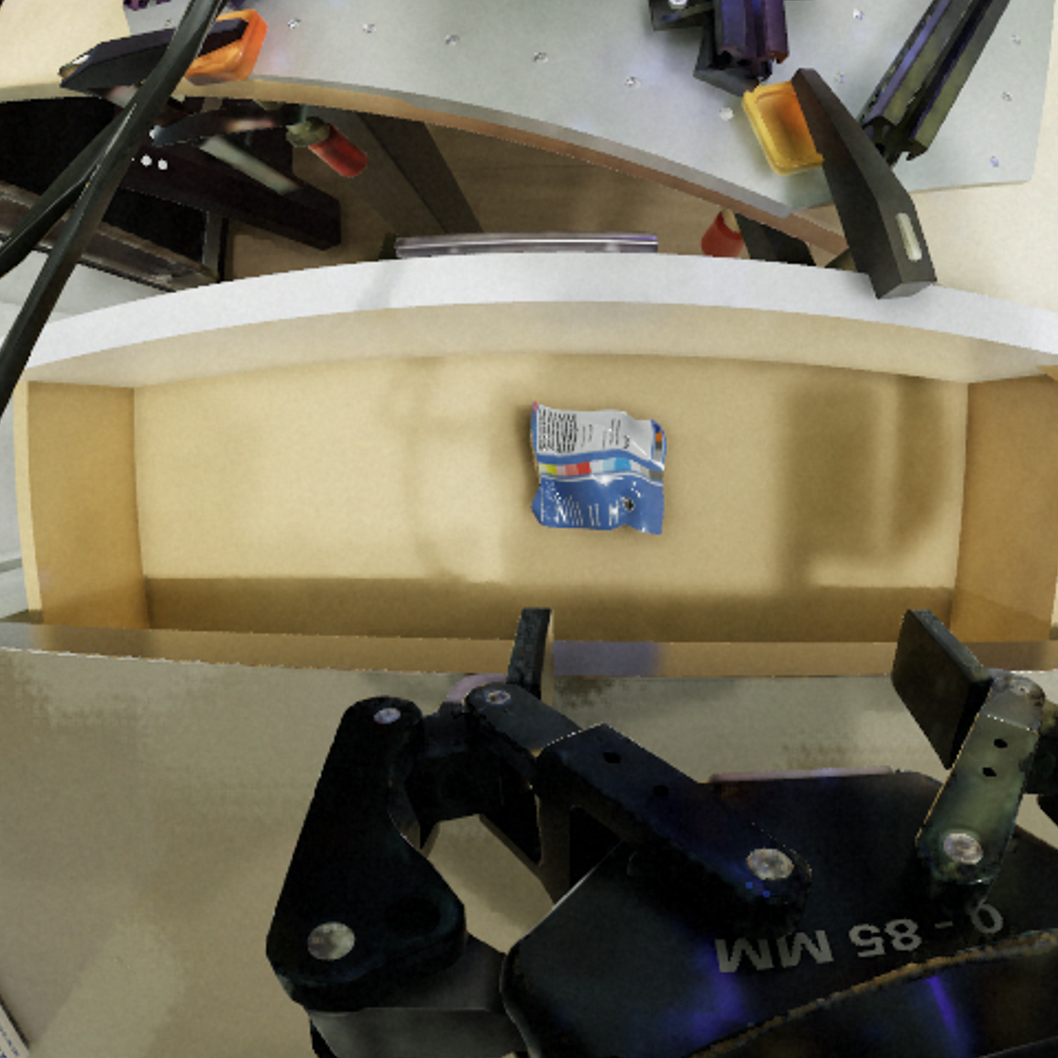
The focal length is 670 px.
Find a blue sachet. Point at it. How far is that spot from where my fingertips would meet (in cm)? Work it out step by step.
Where the fingertips would meet: pixel (724, 622), depth ≈ 17.0 cm
Blue sachet: pixel (575, 449), depth ≈ 35.0 cm
Ahead = object depth − fingertip depth = 35.0 − 17.0 = 18.0 cm
Right of the fingertips ≈ -4.3 cm
Down from the fingertips ≈ -8.6 cm
Straight-line distance = √(ahead² + right² + down²) = √(18.0² + (-4.3)² + (-8.6)²) = 20.4 cm
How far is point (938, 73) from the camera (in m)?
0.186
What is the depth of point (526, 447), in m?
0.360
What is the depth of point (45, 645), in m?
0.211
